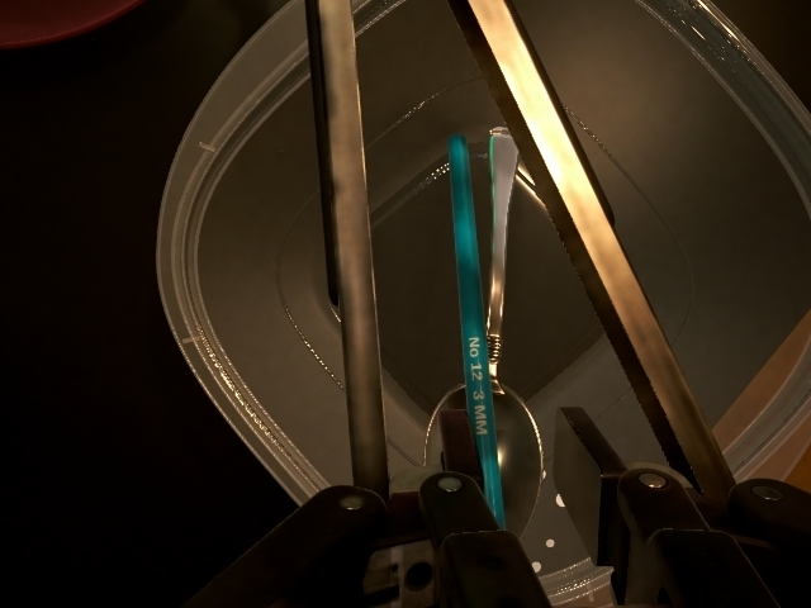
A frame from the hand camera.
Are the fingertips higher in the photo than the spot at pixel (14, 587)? yes
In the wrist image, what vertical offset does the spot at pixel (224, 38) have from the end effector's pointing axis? 12cm up
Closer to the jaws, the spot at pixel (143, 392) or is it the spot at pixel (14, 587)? the spot at pixel (143, 392)
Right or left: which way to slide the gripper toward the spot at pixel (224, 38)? left
